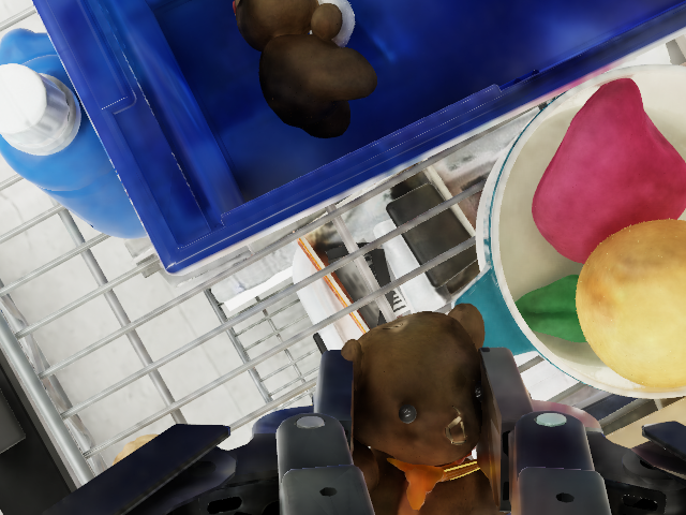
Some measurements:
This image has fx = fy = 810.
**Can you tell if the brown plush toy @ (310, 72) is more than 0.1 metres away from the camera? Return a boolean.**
True

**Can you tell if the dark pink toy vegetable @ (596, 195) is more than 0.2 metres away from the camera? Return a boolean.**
True

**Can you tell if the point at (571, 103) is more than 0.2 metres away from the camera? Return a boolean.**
True

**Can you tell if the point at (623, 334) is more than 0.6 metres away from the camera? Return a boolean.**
False

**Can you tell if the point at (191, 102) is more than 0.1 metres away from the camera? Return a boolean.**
True

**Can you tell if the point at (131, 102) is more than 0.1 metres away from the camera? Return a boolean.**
True

